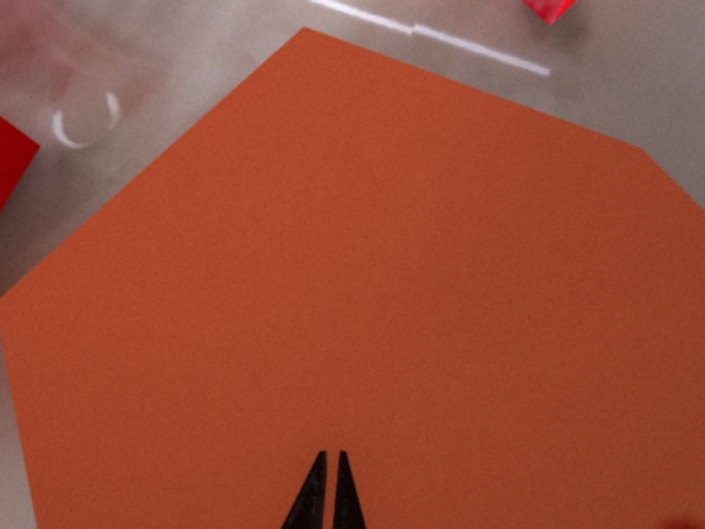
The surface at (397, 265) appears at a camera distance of 158 mm.
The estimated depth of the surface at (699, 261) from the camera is 156 mm.
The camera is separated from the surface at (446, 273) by 156 mm.
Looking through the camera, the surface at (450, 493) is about 134 mm away.
